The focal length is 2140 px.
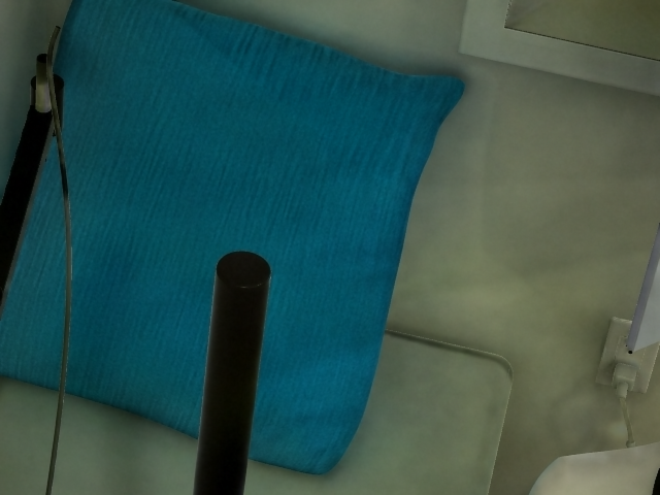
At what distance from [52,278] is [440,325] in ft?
1.681

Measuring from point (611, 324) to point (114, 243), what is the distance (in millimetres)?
619

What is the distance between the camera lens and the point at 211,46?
7.754 ft

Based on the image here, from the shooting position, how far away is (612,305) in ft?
8.431

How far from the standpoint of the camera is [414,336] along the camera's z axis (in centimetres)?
261.9

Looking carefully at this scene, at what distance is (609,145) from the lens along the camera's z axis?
2418 mm

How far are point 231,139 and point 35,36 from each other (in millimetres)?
278

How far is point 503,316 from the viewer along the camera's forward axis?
2.619m

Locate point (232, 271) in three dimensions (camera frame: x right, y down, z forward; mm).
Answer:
(-48, 12, 1043)

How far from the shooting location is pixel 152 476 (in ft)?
7.882

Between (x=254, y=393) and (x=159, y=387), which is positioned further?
(x=159, y=387)

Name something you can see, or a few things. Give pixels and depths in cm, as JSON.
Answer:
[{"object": "white plug", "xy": [621, 384], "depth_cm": 259.5}]

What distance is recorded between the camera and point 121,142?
237.3cm

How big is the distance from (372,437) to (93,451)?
0.323 m

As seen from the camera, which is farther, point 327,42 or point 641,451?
point 327,42

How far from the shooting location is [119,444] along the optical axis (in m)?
2.433

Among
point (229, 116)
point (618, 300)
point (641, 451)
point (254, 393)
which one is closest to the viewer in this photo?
point (254, 393)

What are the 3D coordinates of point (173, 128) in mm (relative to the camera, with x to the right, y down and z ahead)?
(-173, -132, 2362)
